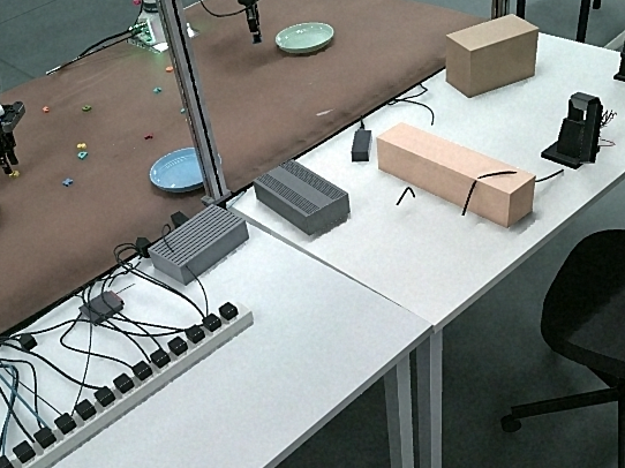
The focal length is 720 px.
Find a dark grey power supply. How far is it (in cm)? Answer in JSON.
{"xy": [293, 201], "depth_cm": 170.8}
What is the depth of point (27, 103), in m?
2.460
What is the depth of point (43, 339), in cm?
159.3
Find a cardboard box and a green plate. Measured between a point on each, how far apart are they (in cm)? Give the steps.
Cardboard box: pixel (503, 40), depth ≈ 196.2 cm
Green plate: pixel (309, 42), depth ≈ 244.3 cm
Gap in the image plane ≈ 54.6 cm
Depth gap = 244.3 − 196.2 = 48.1 cm
Distance = √(gap in the image plane² + depth gap²) = √(54.6² + 48.1²) = 72.8 cm
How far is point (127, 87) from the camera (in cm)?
242.9
